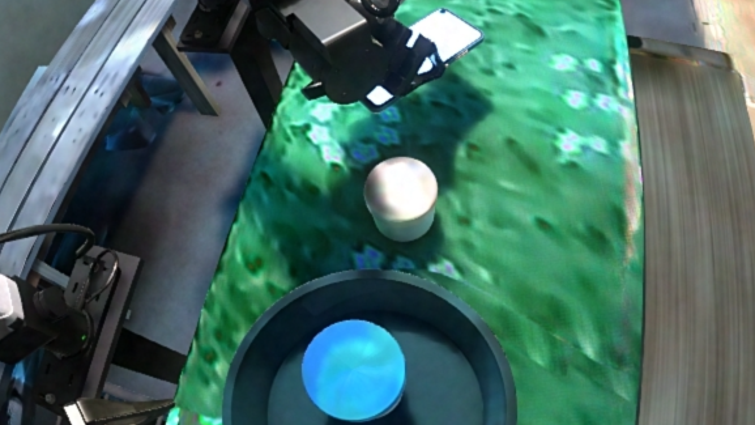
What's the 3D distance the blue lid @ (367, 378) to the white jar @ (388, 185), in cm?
approximately 20.4 centimeters
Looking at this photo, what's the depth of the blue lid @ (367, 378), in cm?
approximately 39.0 centimeters
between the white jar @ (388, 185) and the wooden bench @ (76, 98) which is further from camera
the wooden bench
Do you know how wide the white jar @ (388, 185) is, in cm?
approximately 7.4 centimeters
